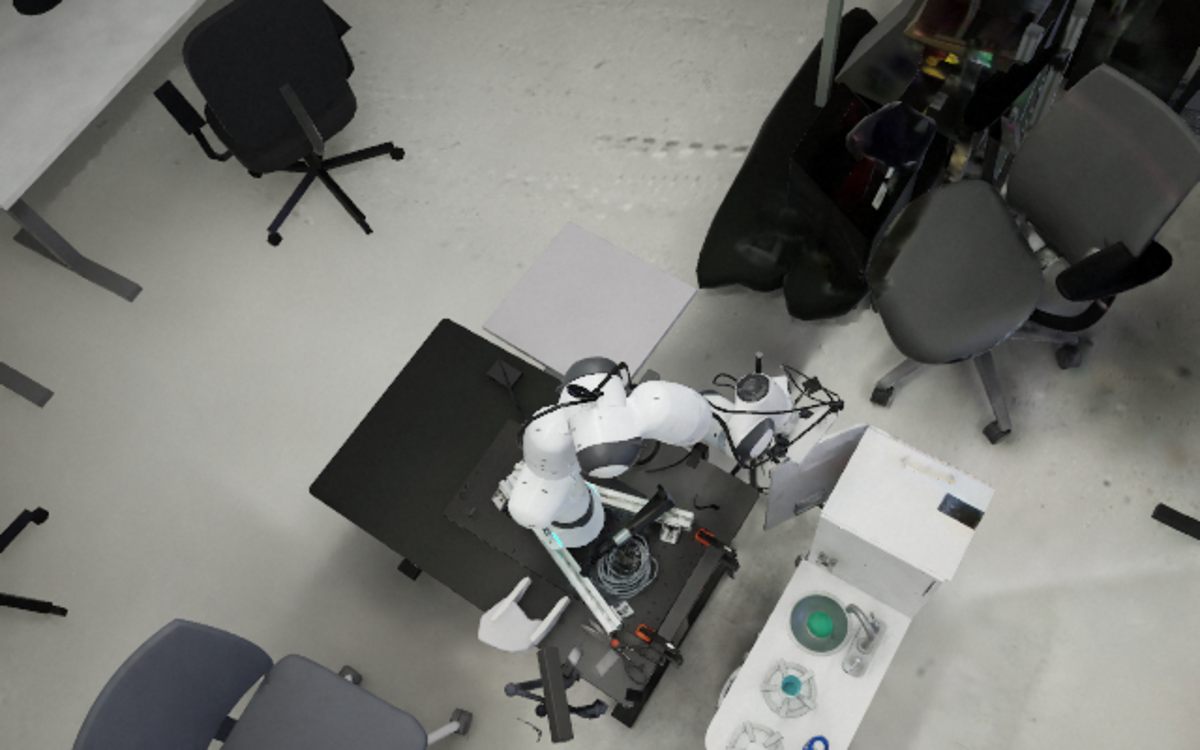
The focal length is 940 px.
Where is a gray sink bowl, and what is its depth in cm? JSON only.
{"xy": [824, 604], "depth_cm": 244.1}
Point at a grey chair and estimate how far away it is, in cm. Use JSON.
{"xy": [990, 274], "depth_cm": 272.0}
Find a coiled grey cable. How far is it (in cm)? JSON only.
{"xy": [642, 584], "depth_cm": 220.4}
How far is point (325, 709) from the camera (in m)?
2.401
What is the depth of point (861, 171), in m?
2.971
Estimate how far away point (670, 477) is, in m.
2.340
